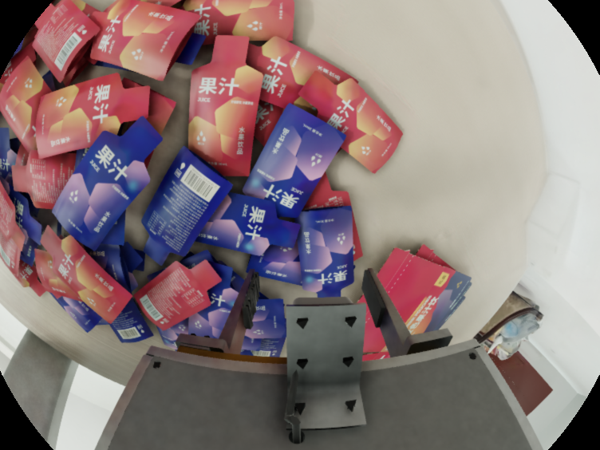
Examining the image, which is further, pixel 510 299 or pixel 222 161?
pixel 510 299

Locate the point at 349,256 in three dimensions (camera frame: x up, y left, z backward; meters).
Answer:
(-0.038, -0.059, -0.269)

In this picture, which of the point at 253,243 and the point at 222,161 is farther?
the point at 253,243

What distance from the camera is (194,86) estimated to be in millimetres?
166

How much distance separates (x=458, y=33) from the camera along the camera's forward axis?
0.674ft

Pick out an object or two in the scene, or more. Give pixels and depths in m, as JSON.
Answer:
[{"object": "red pouch", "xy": [210, 139], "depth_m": 0.192}, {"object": "blue pouch", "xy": [101, 179], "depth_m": 0.145}]

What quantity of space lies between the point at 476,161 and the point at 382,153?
0.224m

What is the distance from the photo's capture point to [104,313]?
0.623 ft

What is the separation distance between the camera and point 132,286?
22.5cm

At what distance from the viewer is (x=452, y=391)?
6.1 centimetres

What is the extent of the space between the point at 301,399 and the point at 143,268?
0.865ft

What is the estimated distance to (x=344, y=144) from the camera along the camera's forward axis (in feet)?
0.758

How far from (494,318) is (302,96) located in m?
2.032

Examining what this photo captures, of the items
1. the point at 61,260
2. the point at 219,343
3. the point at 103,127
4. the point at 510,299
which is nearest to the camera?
the point at 219,343

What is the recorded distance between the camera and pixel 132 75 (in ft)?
0.507

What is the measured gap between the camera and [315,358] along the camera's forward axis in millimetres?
71

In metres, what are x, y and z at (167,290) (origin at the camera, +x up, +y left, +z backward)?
(-0.078, 0.158, -0.236)

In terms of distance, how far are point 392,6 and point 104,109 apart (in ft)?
1.108
